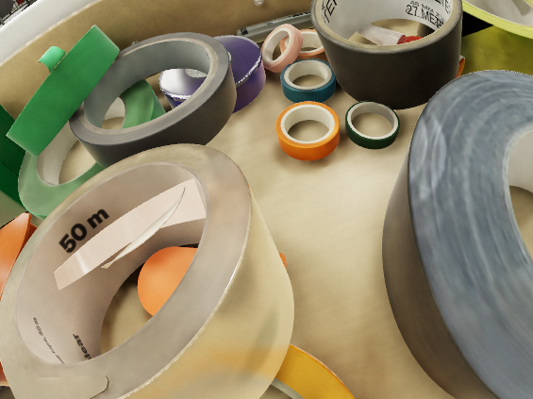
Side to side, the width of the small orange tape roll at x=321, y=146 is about 3.3 cm.
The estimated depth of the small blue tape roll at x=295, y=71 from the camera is 18.6 cm.
